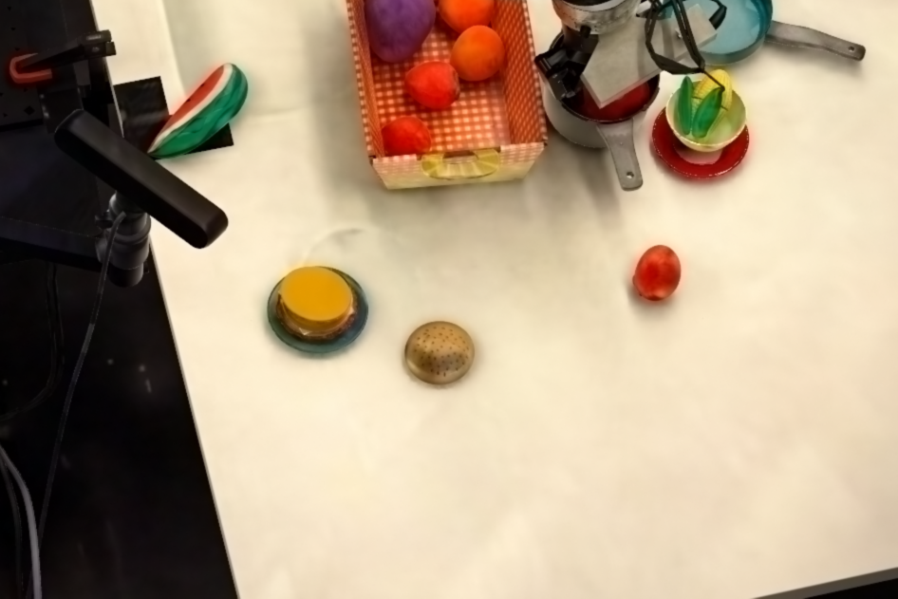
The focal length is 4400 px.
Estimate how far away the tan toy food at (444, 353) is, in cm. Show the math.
Physical size ~ 6.9 cm
Opposite edges: (404, 353), (474, 353)
Size in pixels = 474 - 404 = 70 px
Distance from the camera = focal length * physical size / size in pixels = 4400 * 6.9 / 70 = 433.7 cm
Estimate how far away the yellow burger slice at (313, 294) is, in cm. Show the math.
Physical size ~ 6.9 cm
Opposite edges: (280, 294), (350, 294)
Size in pixels = 350 - 280 = 70 px
Distance from the camera = focal length * physical size / size in pixels = 4400 * 6.9 / 70 = 433.7 cm
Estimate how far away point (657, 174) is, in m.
4.453
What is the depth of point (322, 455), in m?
4.292
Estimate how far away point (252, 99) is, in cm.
450.5
